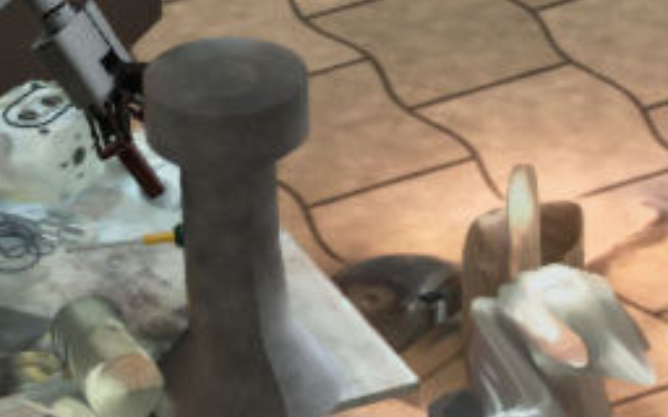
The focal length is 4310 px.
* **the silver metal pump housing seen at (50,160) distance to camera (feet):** 14.5
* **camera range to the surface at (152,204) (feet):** 14.6
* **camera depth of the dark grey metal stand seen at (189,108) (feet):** 12.8
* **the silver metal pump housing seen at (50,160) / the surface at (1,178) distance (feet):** 0.2
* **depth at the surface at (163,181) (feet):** 14.5
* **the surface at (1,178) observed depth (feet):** 14.6
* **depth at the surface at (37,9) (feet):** 14.3
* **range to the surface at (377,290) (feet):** 16.0
